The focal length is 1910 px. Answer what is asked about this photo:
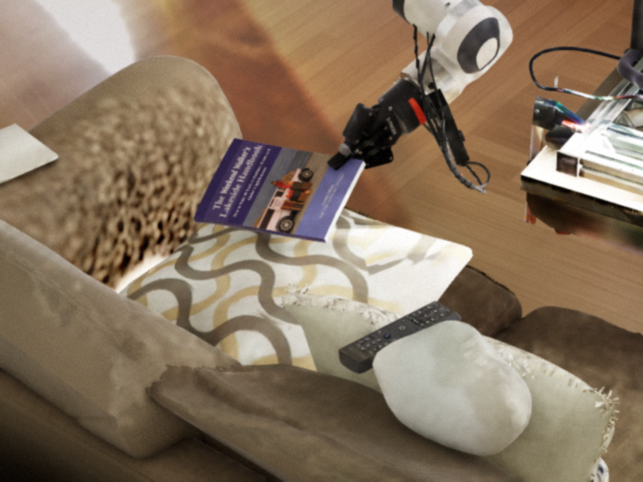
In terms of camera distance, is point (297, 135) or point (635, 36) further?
point (297, 135)

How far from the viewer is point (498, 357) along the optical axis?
2.38 m

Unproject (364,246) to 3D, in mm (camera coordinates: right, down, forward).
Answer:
(66, 8, 2919)

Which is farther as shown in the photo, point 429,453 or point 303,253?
point 303,253

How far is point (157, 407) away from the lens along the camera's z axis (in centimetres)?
243.8

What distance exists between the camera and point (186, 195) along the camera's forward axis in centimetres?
328.4

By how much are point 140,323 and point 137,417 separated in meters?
0.15

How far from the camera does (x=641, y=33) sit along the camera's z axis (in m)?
3.23

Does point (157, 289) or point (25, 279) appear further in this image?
point (157, 289)

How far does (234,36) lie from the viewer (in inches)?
190.52

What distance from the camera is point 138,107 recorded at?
322.0 centimetres

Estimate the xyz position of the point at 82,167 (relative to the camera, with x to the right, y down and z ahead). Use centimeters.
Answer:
(-38.8, -11.9, 310.4)

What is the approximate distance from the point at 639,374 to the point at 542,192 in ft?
1.06

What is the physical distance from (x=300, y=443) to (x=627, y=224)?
848mm

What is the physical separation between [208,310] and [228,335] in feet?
0.22

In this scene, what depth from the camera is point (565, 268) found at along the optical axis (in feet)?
13.17

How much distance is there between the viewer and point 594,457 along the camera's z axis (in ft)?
8.02

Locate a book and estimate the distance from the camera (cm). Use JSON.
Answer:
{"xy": [291, 197], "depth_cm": 293.4}
